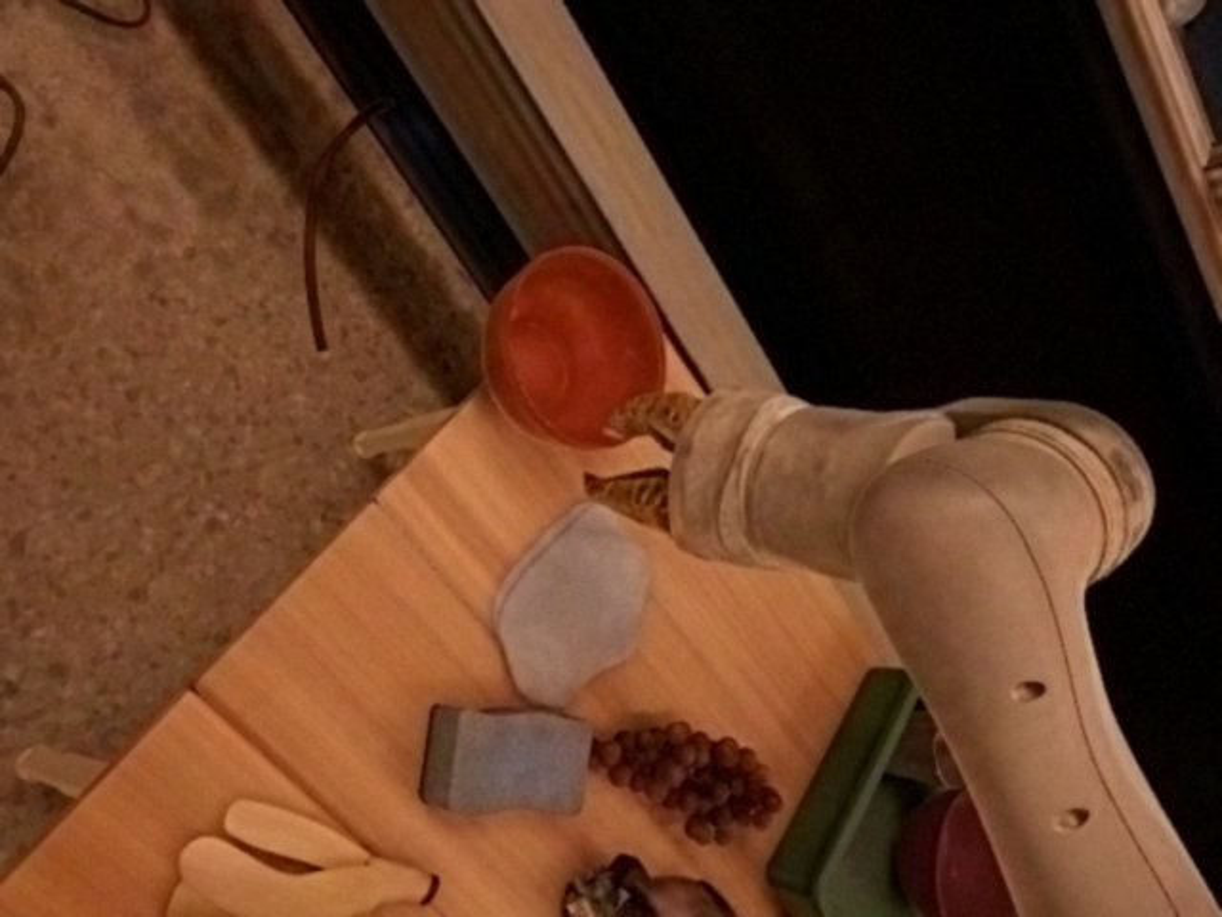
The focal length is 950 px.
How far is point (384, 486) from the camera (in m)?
0.638
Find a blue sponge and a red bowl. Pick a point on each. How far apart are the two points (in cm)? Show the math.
Blue sponge: at (459, 749), depth ≈ 60.1 cm
Red bowl: at (566, 352), depth ≈ 73.4 cm
Gap in the image plane ≈ 27.3 cm
Depth gap = 73.4 - 60.1 = 13.3 cm
Total distance = sqrt(gap in the image plane^2 + depth gap^2) = sqrt(27.3^2 + 13.3^2) = 30.4 cm
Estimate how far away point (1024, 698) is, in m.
0.345
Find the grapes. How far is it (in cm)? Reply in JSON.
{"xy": [724, 818], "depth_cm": 73.8}
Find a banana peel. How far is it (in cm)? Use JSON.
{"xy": [344, 889], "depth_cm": 55.4}
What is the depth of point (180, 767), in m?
0.533
